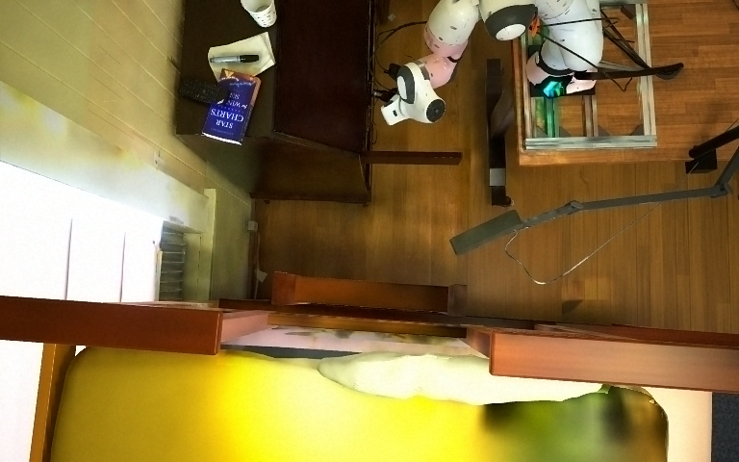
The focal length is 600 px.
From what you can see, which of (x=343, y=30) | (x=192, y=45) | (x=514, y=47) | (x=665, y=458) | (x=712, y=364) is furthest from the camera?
(x=514, y=47)

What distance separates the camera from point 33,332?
858mm

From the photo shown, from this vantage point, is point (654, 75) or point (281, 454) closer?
point (281, 454)

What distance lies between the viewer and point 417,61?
5.677ft

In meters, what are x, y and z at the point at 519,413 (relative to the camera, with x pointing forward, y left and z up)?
(0.923, -0.230, -0.281)

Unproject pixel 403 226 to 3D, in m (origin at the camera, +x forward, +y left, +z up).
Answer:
(2.696, -0.153, 0.019)

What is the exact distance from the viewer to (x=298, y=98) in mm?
1737

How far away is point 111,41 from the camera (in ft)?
4.40

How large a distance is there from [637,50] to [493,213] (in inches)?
37.16

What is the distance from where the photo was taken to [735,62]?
1973 mm

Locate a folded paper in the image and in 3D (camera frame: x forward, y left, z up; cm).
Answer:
(241, 46), at (170.1, 36.4, 52.2)

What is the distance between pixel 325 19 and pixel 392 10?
1.09m

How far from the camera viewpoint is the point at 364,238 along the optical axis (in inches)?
106.14

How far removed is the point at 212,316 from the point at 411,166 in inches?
77.31

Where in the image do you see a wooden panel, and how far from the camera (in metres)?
(313, 27), 1.791 metres

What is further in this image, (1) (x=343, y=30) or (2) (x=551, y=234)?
(2) (x=551, y=234)

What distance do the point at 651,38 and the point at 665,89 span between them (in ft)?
0.59

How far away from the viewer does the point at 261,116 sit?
5.506 feet

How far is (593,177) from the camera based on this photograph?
2691mm
